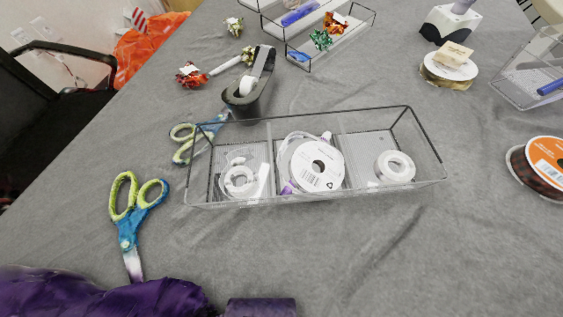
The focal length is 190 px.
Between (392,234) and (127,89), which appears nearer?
(392,234)

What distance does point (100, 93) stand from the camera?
779 millimetres

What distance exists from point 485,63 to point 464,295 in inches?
18.77

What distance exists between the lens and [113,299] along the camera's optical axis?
187 mm

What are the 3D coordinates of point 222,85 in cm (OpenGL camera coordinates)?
(-12.9, 15.8, -40.4)

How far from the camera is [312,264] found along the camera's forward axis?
0.783ft

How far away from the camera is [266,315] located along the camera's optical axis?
187 millimetres

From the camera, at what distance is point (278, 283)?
23.1 cm

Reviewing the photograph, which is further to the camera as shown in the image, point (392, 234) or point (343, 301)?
point (392, 234)

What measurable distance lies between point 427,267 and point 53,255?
49.8 cm

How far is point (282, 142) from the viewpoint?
312mm

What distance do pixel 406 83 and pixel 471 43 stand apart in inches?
9.43

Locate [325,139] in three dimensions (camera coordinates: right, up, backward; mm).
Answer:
(74, 32, -309)

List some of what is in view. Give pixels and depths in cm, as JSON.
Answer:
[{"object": "clear box", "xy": [534, 84], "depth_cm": 31.4}, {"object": "black tape dispenser", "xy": [266, 69], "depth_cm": 35.8}, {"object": "ribbon spool", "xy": [446, 77], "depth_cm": 36.4}]

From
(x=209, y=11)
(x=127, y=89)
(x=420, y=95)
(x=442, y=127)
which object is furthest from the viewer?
(x=209, y=11)

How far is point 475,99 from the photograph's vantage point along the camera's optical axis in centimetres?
36.3

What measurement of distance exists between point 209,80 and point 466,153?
0.507m

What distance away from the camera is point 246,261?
0.243m
